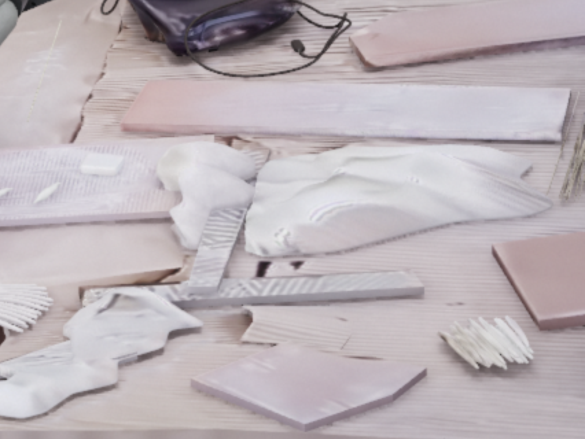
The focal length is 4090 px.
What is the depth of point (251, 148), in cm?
412.9
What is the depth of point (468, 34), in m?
4.308
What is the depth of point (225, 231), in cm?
395.1
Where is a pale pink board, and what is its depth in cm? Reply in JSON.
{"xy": [437, 30], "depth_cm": 432.5}
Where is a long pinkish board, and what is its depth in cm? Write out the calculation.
Pixel: (271, 103)
Endpoints: (131, 104), (567, 114)
Size in the image = sqrt((567 - 131)**2 + (114 - 104)**2) = 436 px
True size ~ 45.3 cm
Distance from the camera = focal length * true size / size in the image = 4090 * 45.3 / 436 = 424.9 cm
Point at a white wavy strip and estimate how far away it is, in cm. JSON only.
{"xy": [24, 391], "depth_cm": 367.8}
